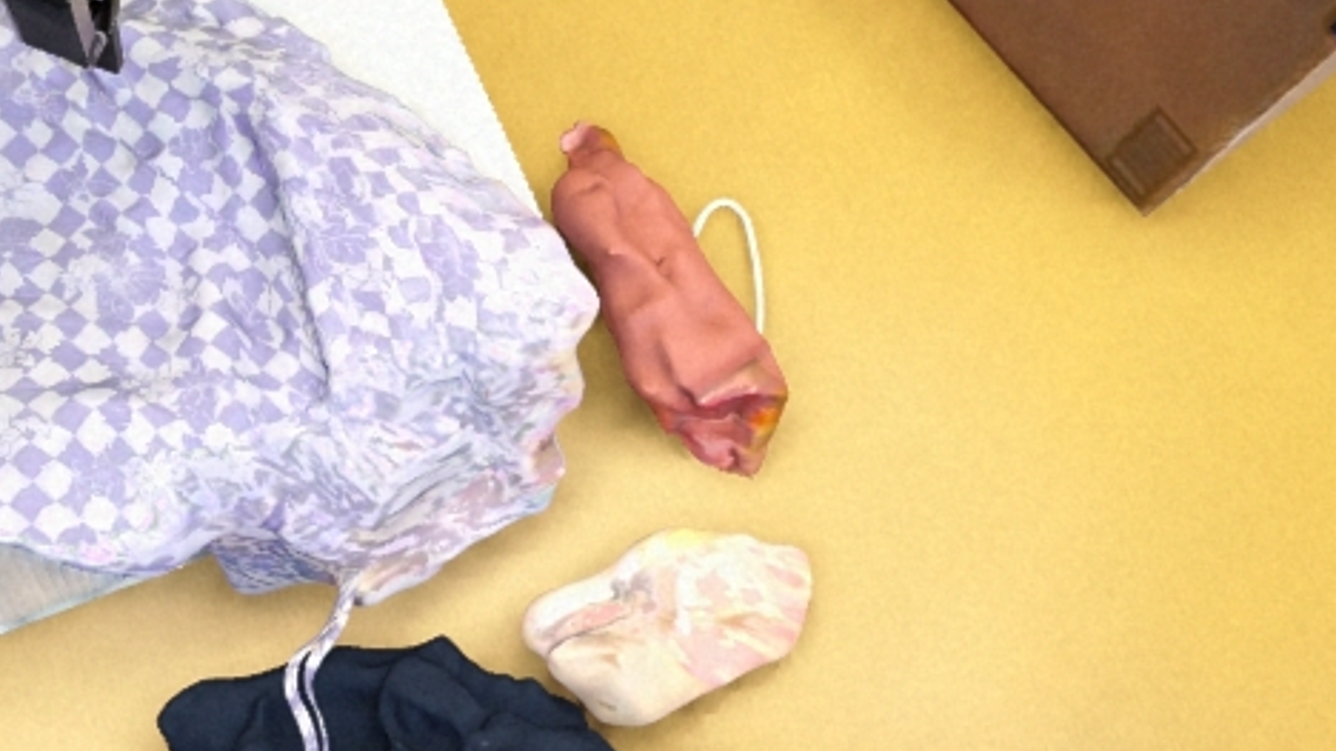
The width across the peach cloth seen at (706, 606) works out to 9.5 cm.
